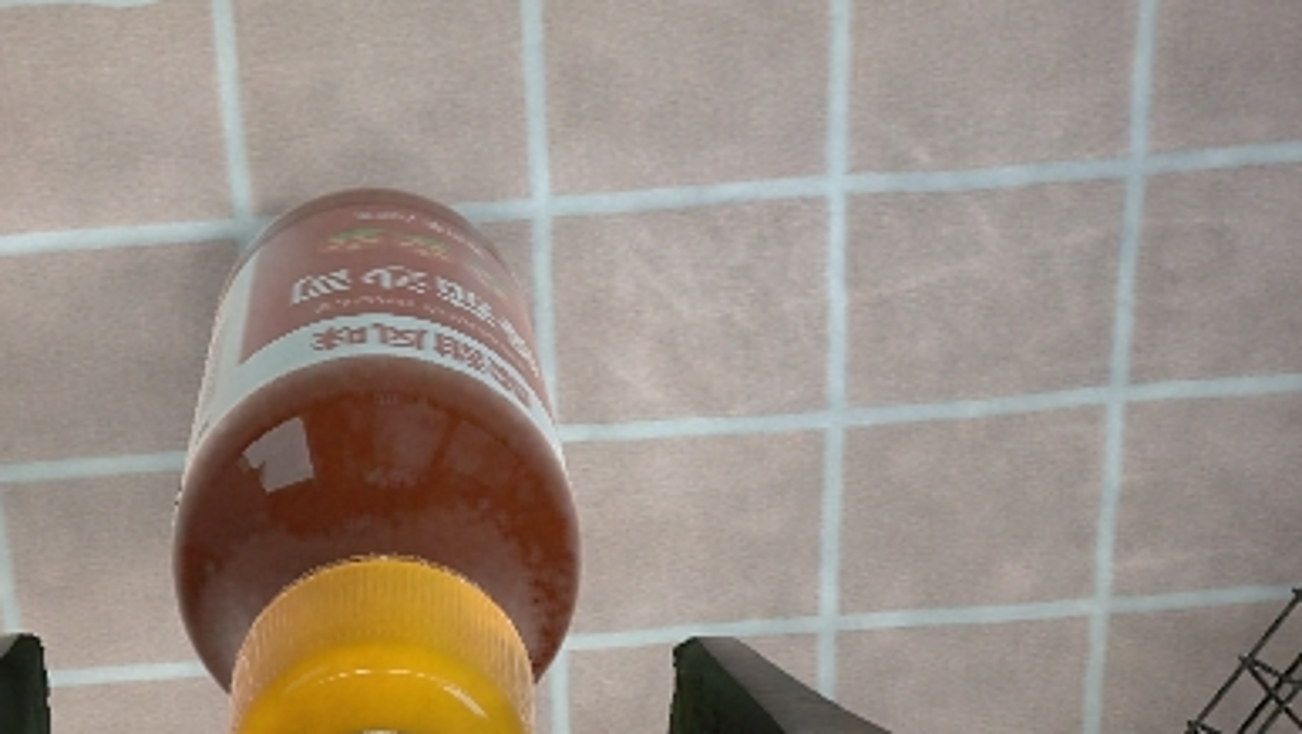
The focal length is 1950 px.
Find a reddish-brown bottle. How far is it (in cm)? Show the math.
Location: (428, 365)
Edge pixels: (188, 445), (554, 429)
Apparent size = √((554 − 188)² + (445 − 429)²) = 366 px
Physical size ≈ 4.5 cm
Depth = focal length × physical size ÷ apparent size = 1950 × 4.5 ÷ 366 = 24.0 cm
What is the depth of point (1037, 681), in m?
0.346
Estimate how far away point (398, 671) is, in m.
0.185
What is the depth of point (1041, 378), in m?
0.323
